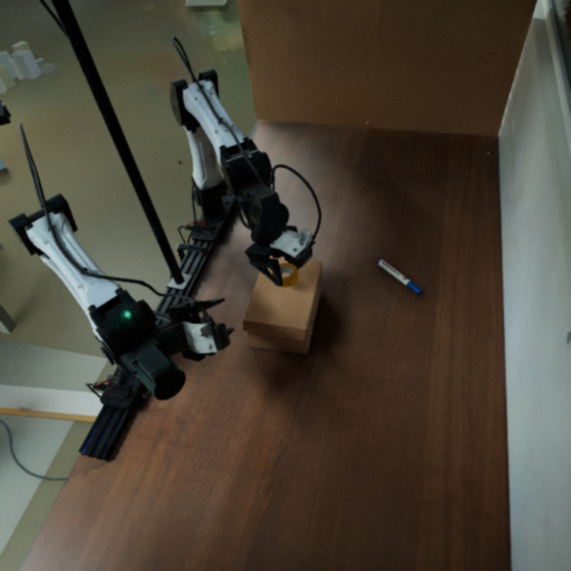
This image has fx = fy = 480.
1. What's the length of the vector from the spot at (x=467, y=177) to the spot at (x=205, y=291)?
(A) 0.31 m
(B) 0.83 m
(C) 0.51 m
(D) 1.36 m
B
2. What's the length of the vector from the spot at (x=542, y=4) to the spot at (x=469, y=52)?
(A) 0.70 m
(B) 0.38 m
(C) 0.20 m
(D) 0.11 m
C
3. What's the length of the vector from the spot at (x=239, y=310) to the spot at (x=270, y=329)?
(A) 0.17 m
(B) 0.10 m
A
4. How far is the spot at (x=205, y=291) from where the picture was taken?
(A) 2.07 m
(B) 0.43 m
(C) 1.22 m
(D) 0.72 m
C
5. What depth would a depth sensor at the camera report for the spot at (x=270, y=329)?
(A) 1.45 m
(B) 2.92 m
(C) 2.06 m
(D) 1.02 m
D
6. what depth is the spot at (x=239, y=310) at
(A) 1.17 m
(B) 1.80 m
A
7. Give me the range from the camera to the spot at (x=467, y=177).
(A) 2.36 m
(B) 1.42 m
B
